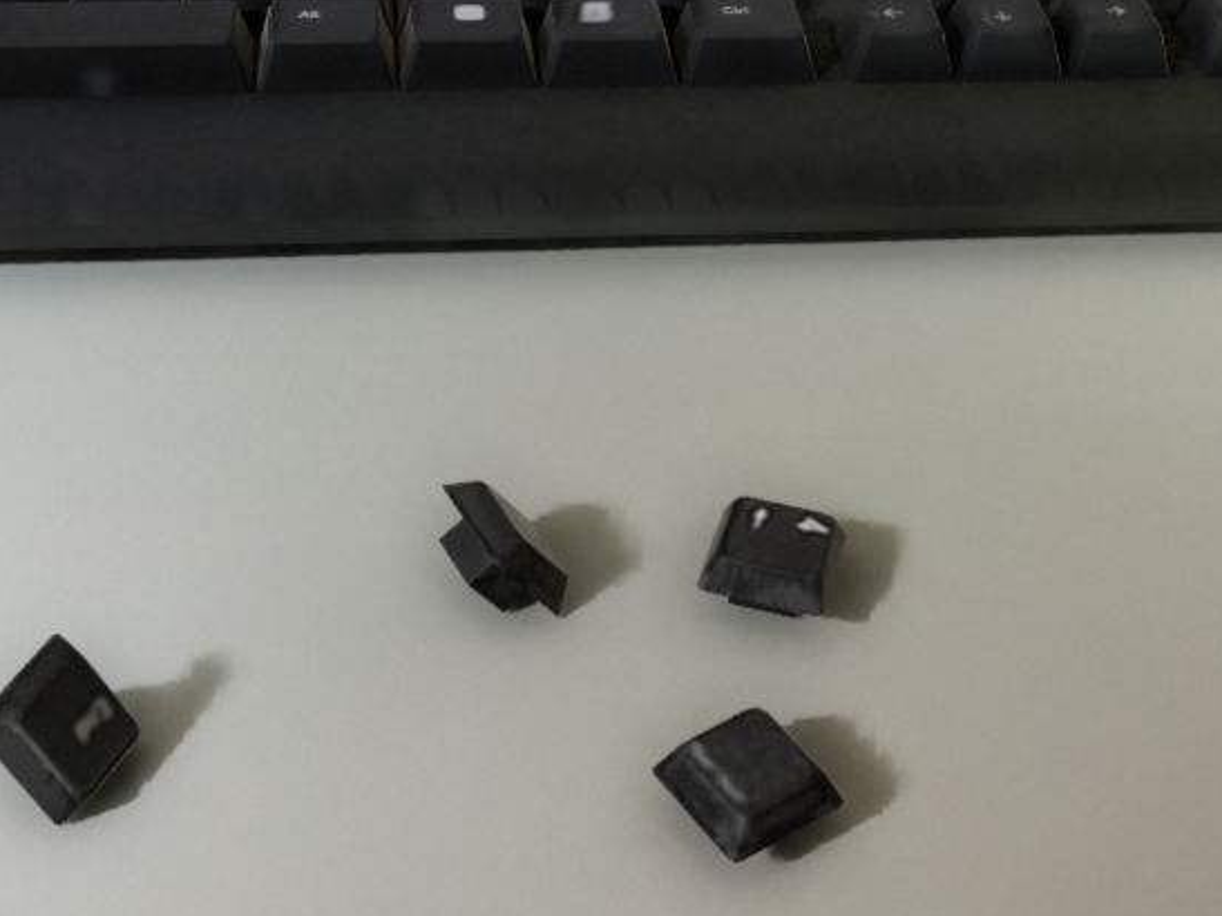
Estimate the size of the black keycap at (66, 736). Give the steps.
Physical span ≈ 1.7 cm
Edges: (11, 681), (106, 777)
Span in the image = √((106 - 11)² + (777 - 681)²) = 135 px
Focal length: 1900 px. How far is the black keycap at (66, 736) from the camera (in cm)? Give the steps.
Depth = focal length × physical span / span in the image = 1900 × 1.7 / 135 = 23.9 cm
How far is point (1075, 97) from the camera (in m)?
0.322
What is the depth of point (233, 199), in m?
0.307
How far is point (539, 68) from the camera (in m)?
0.322
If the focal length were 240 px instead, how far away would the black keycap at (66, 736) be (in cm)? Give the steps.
Depth = focal length × physical span / span in the image = 240 × 1.7 / 135 = 3.0 cm
